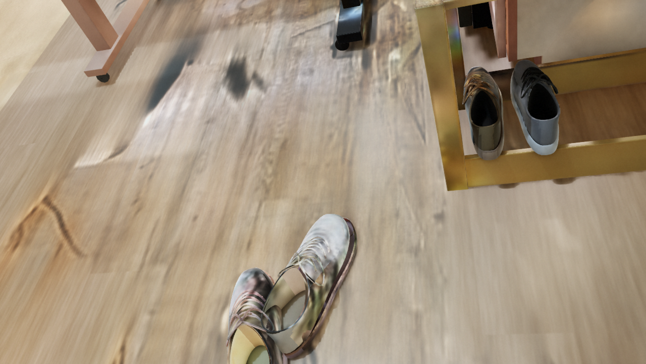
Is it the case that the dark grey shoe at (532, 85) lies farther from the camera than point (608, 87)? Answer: nope
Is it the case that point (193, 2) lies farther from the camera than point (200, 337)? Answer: yep
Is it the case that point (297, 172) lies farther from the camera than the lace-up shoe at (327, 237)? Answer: yep
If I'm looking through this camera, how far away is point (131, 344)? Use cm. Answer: 111.5
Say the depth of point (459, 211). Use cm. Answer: 110.4
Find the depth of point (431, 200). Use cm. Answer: 114.2
